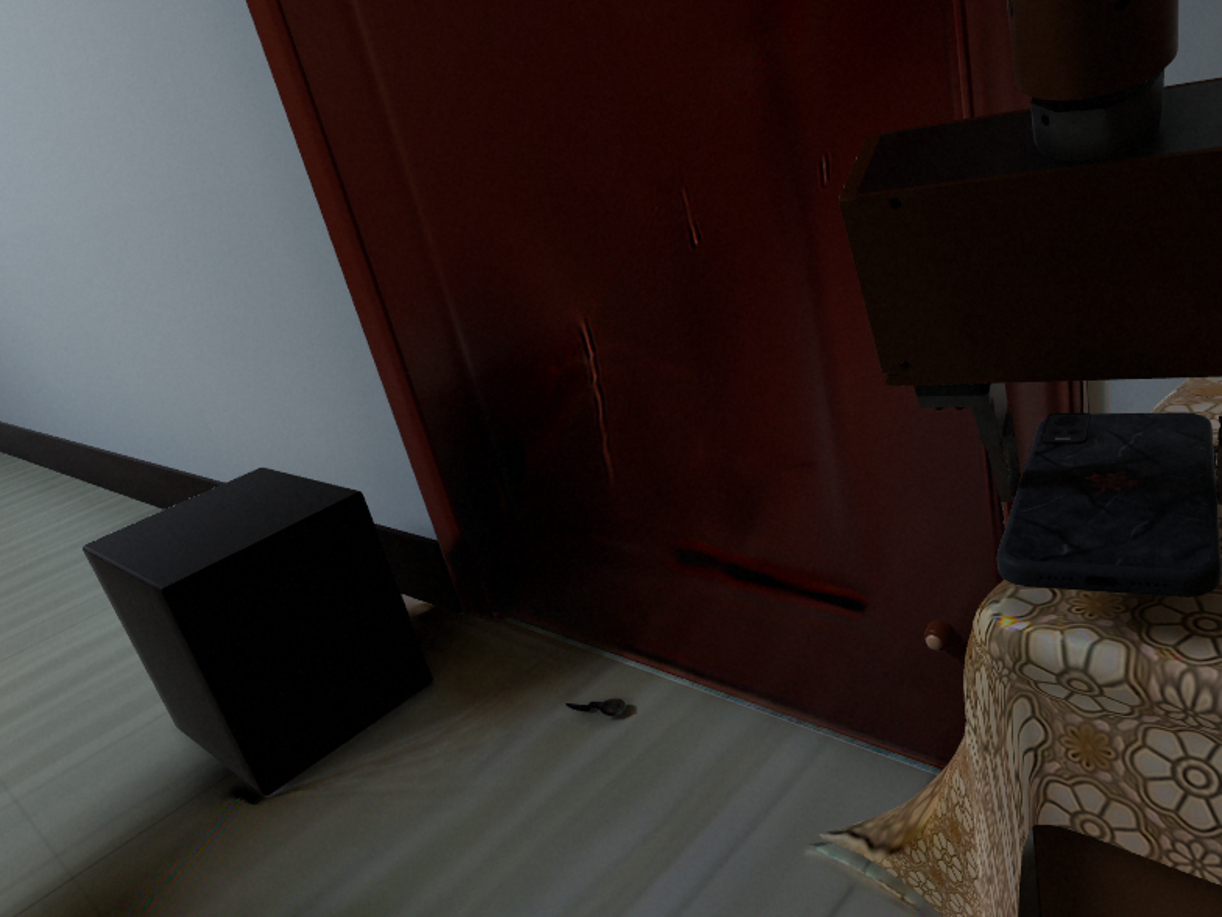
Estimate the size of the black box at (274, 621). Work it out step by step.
Real size ≈ 41.1 cm
Opposite edges: (206, 491), (340, 745)
Apparent size = √((340 − 206)² + (745 − 491)²) = 287 px
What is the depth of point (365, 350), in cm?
132.1
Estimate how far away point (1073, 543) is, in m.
0.34
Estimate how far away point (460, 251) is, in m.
1.08
